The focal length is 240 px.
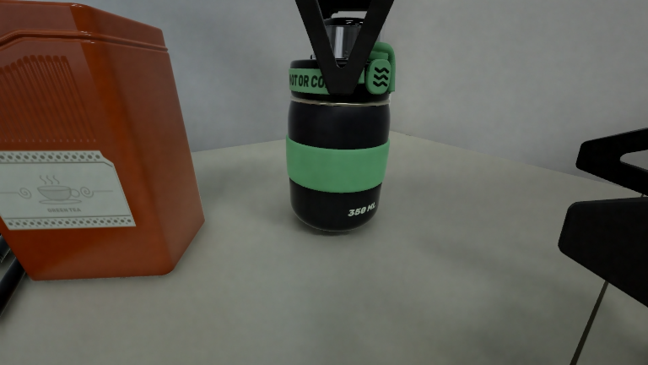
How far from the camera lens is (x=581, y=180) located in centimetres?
31.0

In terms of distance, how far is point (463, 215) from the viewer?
0.741 ft

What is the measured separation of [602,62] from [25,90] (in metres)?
0.507

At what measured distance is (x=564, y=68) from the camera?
12.30 inches

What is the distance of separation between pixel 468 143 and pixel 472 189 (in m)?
0.192

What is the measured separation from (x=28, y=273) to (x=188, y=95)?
279 millimetres

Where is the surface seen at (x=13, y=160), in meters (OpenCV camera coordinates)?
(-0.148, -0.010, 0.114)

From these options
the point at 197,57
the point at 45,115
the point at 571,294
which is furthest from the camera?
the point at 197,57

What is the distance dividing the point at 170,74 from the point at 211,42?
0.241 metres

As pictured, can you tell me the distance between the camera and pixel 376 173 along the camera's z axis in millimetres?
173

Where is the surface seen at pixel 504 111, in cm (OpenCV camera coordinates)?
(28.3, -11.1, 37.5)

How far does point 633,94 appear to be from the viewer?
27.3 cm

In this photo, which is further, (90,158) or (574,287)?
(574,287)

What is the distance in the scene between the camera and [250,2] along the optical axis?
1.166ft

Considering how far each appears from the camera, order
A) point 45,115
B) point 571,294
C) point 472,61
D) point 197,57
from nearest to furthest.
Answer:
point 45,115
point 571,294
point 197,57
point 472,61

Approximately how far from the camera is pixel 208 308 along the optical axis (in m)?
0.131

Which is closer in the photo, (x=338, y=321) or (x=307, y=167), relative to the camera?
(x=338, y=321)

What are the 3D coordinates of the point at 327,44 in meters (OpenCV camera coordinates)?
(0.002, -0.074, 0.129)

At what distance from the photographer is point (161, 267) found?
0.148 m

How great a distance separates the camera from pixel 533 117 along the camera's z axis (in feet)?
1.142

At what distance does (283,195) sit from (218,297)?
12.8 centimetres

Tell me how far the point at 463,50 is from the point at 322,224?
410 mm
